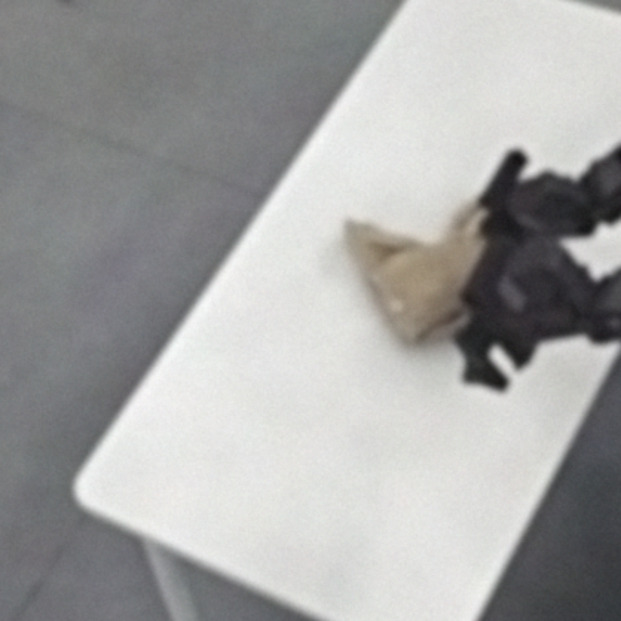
sensor-to-pixel <375, 306> distance: 7.0 ft
camera depth of pixel <208, 459>: 6.5 ft
pixel <24, 534> camera distance: 9.4 ft
pixel <281, 155> / pixel <375, 306> distance: 4.4 ft
